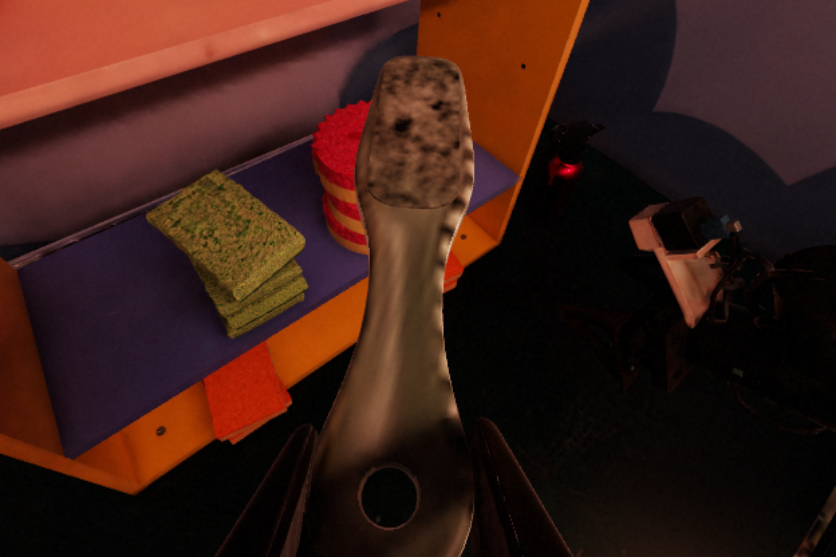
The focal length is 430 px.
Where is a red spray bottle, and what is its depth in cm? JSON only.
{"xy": [556, 196], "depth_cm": 60.7}
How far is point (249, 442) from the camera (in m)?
0.456
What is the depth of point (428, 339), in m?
0.106
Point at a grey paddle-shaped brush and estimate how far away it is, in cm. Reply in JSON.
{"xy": [395, 413], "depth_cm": 9.6}
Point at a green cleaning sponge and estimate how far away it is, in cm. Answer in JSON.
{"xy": [212, 205], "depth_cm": 36.1}
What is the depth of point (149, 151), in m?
0.517
